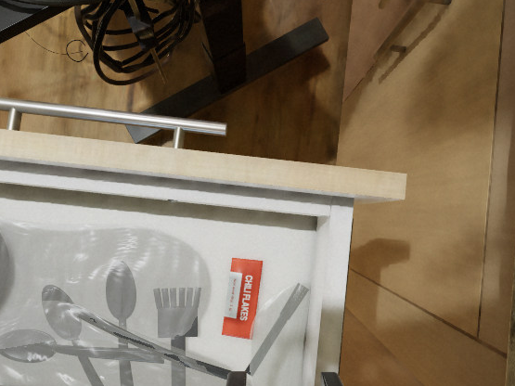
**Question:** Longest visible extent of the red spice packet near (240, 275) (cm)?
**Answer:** 6.9 cm

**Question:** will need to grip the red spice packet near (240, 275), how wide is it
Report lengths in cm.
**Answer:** 2.8 cm

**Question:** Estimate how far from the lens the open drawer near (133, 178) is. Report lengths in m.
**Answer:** 0.276 m

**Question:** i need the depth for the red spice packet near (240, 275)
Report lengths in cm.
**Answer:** 32.2 cm

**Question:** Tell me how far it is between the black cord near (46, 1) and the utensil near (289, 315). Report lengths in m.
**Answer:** 0.341 m

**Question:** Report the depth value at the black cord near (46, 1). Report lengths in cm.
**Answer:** 31.3 cm

